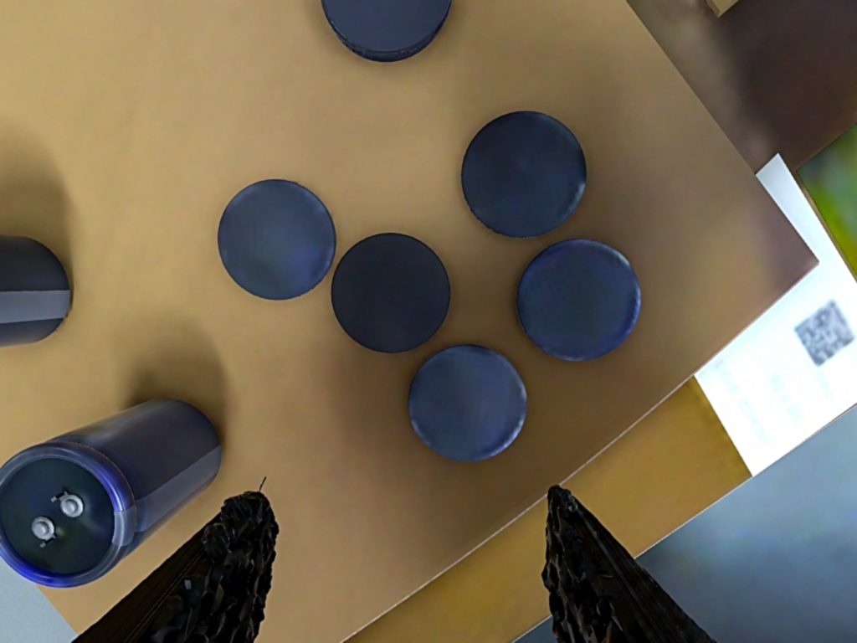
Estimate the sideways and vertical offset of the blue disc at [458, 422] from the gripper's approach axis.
1.4 cm right, then 3.3 cm down
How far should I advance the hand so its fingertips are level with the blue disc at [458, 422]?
6.3 cm
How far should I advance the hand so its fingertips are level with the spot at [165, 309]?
8.6 cm
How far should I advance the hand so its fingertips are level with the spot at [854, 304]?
8.7 cm
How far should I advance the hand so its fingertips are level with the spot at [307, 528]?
5.1 cm
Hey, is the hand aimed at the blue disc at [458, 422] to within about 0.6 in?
no
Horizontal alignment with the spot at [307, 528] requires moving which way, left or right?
left
